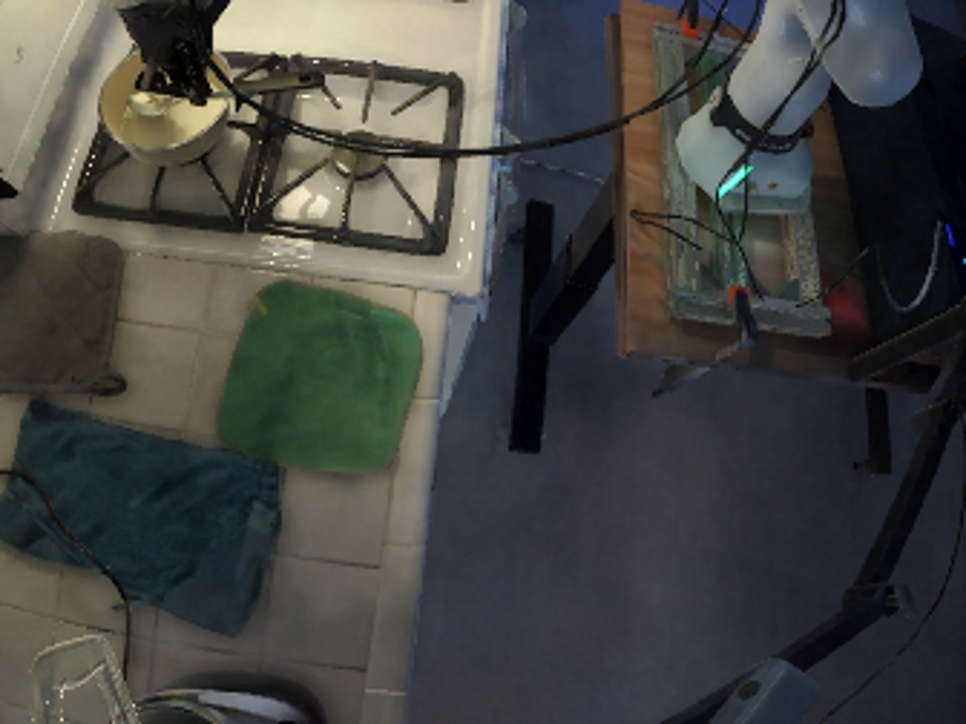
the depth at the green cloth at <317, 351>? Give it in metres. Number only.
0.736

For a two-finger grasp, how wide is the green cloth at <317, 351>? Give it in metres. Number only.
0.196

